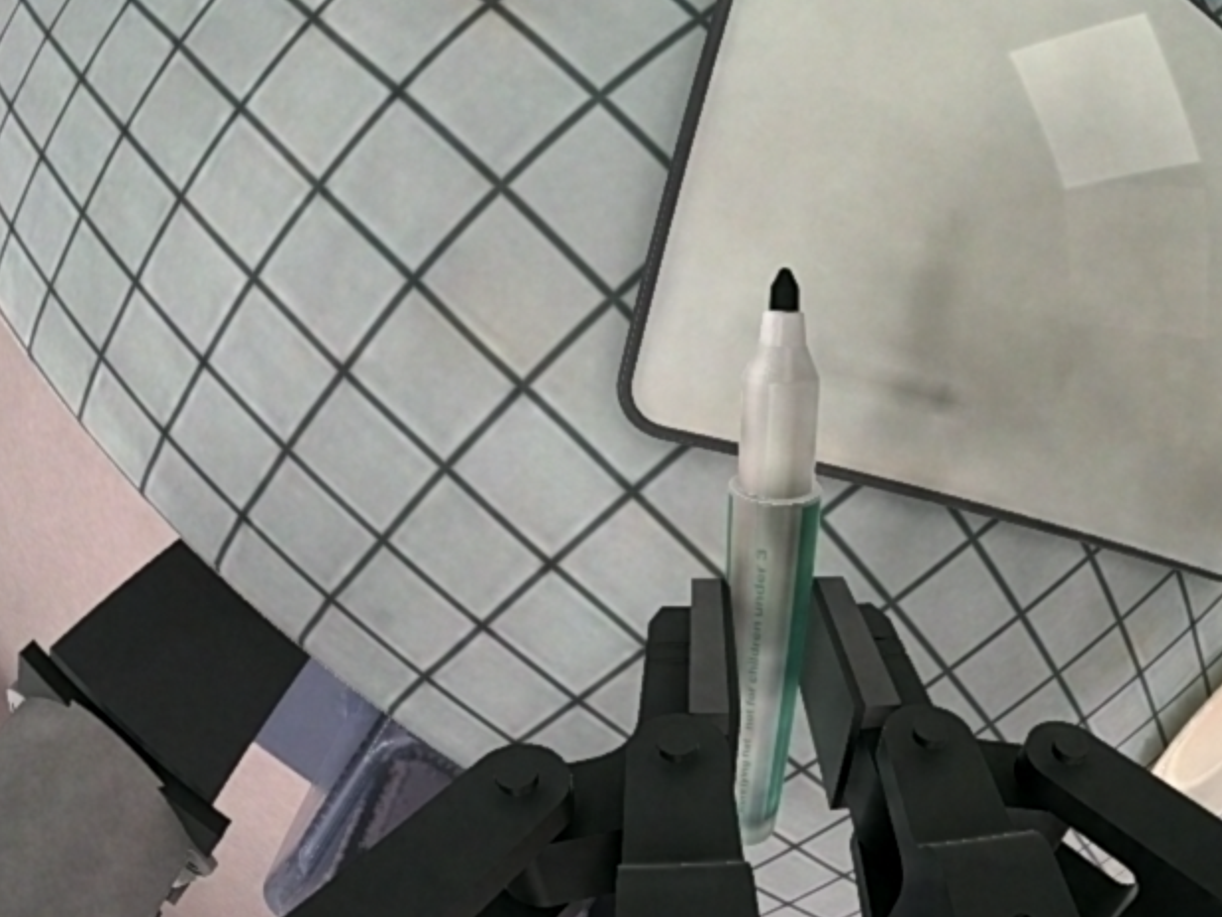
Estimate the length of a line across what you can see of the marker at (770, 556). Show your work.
Actual size ≈ 1.5 cm
Edges: (726, 555), (815, 558)
Size in pixels = √((815 - 726)² + (558 - 555)²) = 89 px
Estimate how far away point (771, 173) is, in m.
0.148
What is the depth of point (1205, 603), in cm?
22.6
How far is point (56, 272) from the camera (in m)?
0.141
